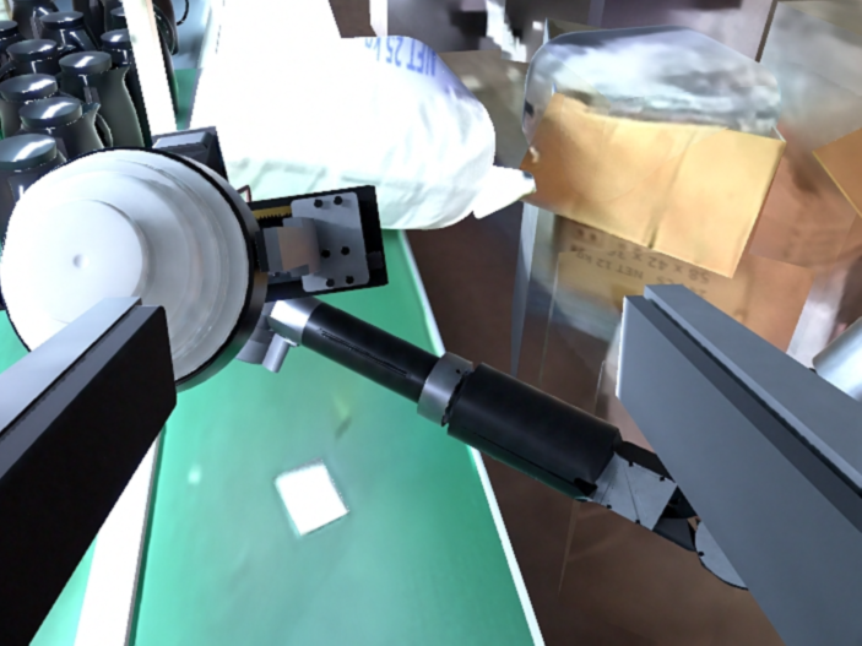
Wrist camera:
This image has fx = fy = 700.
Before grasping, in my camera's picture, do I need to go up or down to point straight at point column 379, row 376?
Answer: down
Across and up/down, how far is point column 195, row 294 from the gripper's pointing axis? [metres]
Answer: 0.052 m left, then 0.029 m down
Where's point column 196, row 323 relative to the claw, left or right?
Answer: left
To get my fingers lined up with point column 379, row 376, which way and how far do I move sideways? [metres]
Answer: 0.007 m left
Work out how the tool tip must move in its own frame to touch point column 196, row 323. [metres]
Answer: 0.053 m left, then 0.037 m down, then 0.106 m forward
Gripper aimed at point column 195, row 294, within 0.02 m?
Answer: no
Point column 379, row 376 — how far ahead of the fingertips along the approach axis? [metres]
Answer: 0.354 m
